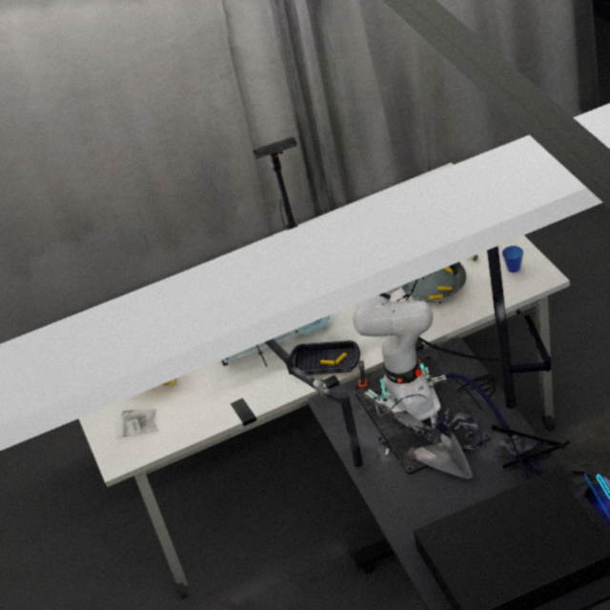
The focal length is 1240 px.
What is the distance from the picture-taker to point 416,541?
3.76 meters

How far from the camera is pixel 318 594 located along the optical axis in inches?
183.18

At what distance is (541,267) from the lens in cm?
468.8

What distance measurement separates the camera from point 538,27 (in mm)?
5565

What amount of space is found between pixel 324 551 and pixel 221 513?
48.2 centimetres

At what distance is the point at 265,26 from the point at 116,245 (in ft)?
3.78

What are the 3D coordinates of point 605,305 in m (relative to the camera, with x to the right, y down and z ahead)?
(1.339, 0.002, 5.542)

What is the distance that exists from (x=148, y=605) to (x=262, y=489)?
669 millimetres

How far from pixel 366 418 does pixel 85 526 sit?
1485mm

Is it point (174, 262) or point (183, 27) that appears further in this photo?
point (174, 262)

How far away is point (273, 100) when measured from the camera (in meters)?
5.20

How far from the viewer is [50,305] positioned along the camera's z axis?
5446 mm

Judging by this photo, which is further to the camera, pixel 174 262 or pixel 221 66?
pixel 174 262

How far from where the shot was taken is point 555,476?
3799 mm

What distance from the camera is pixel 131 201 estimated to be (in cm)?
530.3

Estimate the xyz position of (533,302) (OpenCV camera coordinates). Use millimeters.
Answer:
(846, -9, 4612)

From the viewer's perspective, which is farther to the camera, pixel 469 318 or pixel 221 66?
pixel 221 66
